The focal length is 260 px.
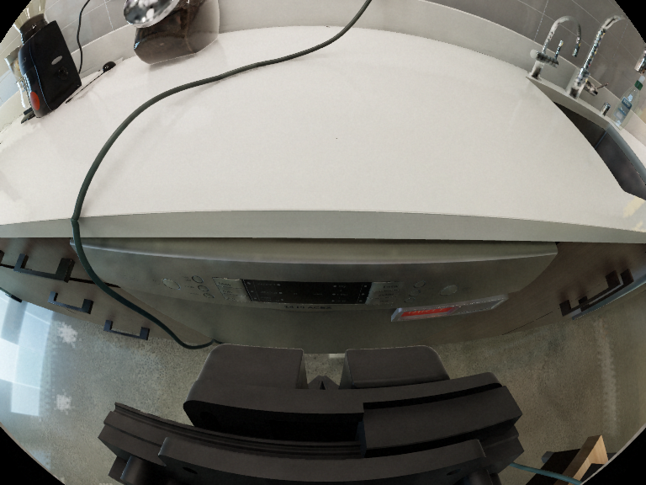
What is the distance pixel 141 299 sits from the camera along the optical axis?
35.3 cm

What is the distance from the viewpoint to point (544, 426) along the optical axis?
0.682 metres

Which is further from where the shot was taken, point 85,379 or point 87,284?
point 85,379

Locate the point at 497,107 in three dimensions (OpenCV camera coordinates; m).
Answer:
(0.261, -0.202, 0.293)

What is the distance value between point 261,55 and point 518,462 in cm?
161.8

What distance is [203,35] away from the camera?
1.225 ft

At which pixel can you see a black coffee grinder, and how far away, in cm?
[76,83], 38.7 cm

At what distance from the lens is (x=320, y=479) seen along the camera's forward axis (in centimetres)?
2.4

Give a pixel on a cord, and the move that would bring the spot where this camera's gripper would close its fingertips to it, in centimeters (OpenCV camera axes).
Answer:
(142, 107), offset (-20.1, -23.7, 7.0)

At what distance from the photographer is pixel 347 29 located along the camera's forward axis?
32.0cm

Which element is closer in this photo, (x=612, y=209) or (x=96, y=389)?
(x=612, y=209)

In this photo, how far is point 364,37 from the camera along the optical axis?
42.8 centimetres

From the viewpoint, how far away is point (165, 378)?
2.703 feet

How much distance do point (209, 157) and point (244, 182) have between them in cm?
5.0

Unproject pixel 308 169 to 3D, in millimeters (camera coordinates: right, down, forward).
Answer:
(-11, -57, 198)

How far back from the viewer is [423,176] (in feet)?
0.652

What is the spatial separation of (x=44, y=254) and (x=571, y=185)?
0.797 metres

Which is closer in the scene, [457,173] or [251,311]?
[457,173]

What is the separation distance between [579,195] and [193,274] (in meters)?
0.449
